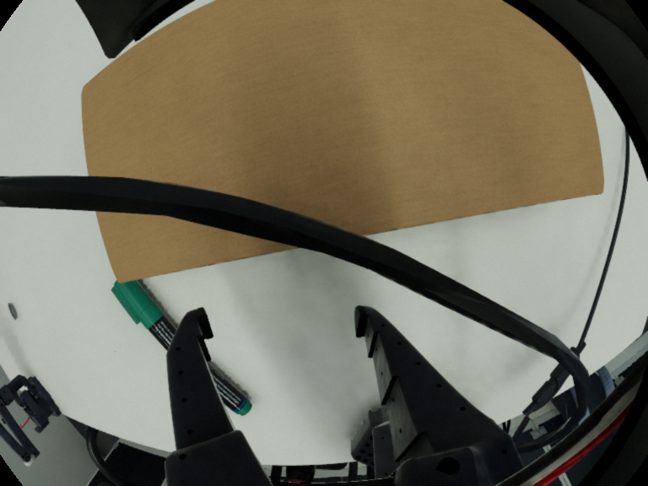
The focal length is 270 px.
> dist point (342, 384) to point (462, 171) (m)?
0.154 m
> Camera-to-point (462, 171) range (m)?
0.084 m
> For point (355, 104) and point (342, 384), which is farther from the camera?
point (342, 384)
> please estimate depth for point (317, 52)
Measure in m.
0.078 m
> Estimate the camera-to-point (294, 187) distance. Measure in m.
0.091 m
